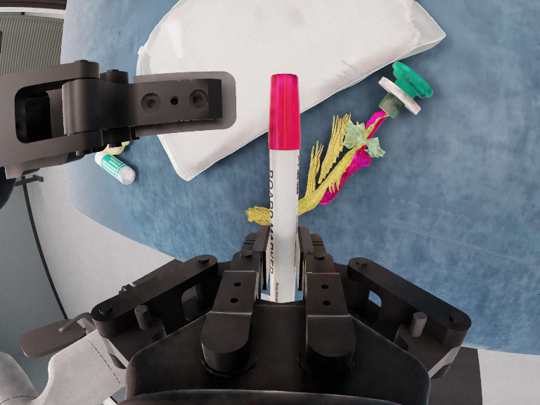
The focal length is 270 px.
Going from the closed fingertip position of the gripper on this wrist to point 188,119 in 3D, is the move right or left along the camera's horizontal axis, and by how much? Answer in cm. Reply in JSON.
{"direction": "left", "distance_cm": 3.5}

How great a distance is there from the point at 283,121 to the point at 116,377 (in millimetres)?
451

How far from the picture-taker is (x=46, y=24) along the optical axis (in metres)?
0.72

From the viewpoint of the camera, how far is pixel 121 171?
354 mm

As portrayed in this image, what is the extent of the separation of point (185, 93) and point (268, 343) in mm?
81

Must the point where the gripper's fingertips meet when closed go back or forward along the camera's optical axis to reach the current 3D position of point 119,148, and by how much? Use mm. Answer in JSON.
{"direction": "forward", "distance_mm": 198}

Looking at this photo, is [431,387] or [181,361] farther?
[431,387]

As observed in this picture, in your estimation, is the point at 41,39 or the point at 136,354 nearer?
the point at 136,354

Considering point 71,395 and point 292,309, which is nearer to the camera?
point 292,309

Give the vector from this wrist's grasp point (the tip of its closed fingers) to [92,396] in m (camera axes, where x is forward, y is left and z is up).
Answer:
(0.119, 0.279, -0.270)

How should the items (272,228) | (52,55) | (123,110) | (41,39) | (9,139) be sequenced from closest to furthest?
(9,139), (123,110), (272,228), (41,39), (52,55)

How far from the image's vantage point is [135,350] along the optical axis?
0.07 meters

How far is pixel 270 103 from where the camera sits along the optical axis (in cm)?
13.2

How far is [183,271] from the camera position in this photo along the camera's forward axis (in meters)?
0.10

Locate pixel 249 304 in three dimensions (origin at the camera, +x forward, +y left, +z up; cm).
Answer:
(7.7, 0.6, -3.1)

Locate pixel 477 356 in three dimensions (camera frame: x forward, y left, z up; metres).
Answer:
(0.296, -0.334, -0.248)

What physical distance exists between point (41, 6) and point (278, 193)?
124.3 centimetres

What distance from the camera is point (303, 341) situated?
69 millimetres

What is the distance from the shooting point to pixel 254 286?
0.283ft

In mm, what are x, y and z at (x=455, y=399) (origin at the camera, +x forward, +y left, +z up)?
(234, -249, -265)

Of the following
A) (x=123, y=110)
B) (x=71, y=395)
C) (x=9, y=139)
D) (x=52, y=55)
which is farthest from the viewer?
(x=52, y=55)

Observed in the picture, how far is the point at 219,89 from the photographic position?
0.09 metres

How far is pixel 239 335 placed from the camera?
0.200 feet

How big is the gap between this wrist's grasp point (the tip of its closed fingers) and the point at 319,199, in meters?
0.09

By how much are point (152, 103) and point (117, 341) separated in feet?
0.27

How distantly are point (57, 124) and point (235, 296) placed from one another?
86mm

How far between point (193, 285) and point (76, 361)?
1.278 ft
